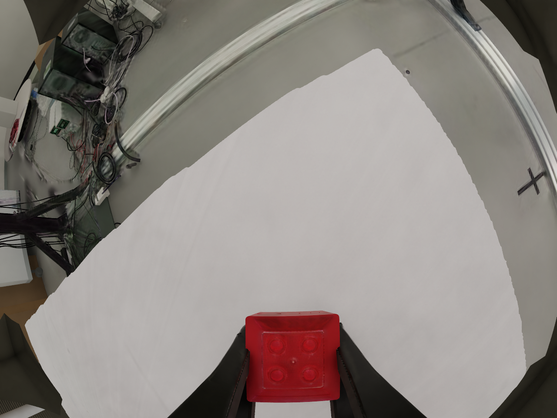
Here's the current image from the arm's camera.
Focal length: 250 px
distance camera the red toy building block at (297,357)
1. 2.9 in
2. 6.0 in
1. 2.9 in
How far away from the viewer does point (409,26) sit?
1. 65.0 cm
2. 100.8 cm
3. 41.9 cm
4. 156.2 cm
1. 65.0 cm
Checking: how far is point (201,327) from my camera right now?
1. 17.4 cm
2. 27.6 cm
1. 17.4 cm
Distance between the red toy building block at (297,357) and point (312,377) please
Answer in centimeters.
0.9 cm.
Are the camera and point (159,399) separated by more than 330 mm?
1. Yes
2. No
2. No
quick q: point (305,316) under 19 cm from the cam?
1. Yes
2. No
1. Yes
